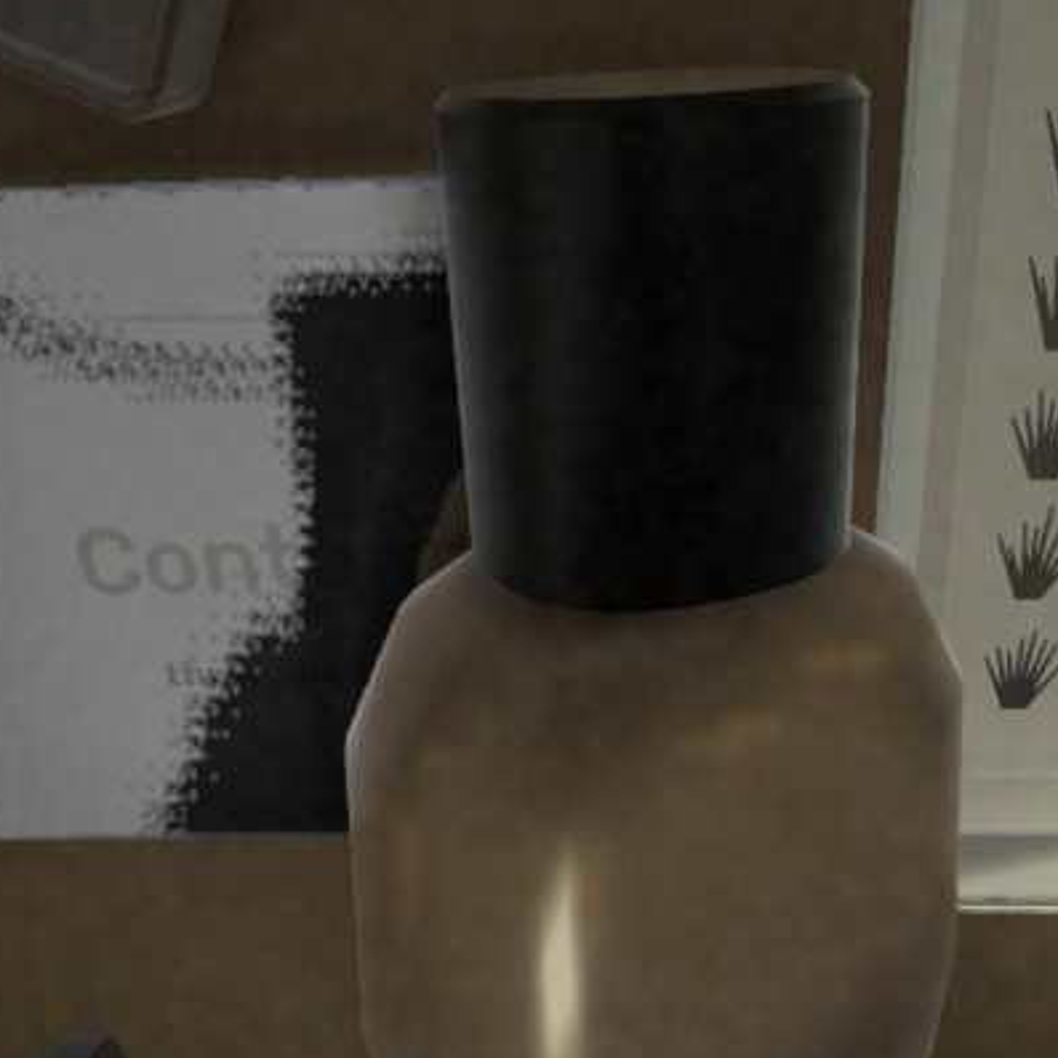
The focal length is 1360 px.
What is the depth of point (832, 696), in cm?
9.6
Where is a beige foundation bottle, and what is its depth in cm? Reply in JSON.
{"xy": [571, 960], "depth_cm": 9.5}
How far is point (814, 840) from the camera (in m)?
0.099
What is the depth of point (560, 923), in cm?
9.4
